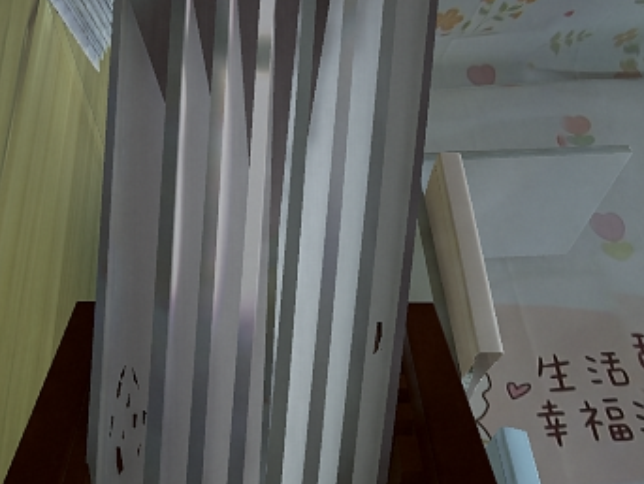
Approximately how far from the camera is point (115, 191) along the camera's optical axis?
7.6 centimetres

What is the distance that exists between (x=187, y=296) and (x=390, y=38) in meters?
0.041

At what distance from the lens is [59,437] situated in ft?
0.222

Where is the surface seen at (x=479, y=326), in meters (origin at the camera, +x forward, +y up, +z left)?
(0.429, -0.050, -0.092)

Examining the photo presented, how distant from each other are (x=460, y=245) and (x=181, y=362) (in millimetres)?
384

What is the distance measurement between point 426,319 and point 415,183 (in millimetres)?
16

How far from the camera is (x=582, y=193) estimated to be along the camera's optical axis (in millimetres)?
607

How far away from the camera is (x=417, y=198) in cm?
7.7

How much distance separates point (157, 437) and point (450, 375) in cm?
3.1

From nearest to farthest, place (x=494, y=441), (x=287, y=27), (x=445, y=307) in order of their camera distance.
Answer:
1. (x=287, y=27)
2. (x=494, y=441)
3. (x=445, y=307)

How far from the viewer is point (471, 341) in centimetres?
43.0

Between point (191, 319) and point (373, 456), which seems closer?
point (373, 456)

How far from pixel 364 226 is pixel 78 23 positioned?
1.336 feet

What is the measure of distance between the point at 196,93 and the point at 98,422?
0.050 meters

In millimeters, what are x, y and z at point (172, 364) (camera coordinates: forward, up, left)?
(78, -13, 17)

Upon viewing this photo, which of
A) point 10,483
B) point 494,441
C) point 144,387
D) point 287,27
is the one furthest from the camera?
point 494,441

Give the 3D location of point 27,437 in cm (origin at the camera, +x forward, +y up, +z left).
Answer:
(6.7, -1.9, 2.8)

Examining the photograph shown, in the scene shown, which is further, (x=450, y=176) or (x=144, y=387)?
(x=450, y=176)

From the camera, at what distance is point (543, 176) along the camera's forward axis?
58.2cm

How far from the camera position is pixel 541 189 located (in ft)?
1.959

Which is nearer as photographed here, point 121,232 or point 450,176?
point 121,232

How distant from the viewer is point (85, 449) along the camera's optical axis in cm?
6.8

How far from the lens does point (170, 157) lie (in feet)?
0.259
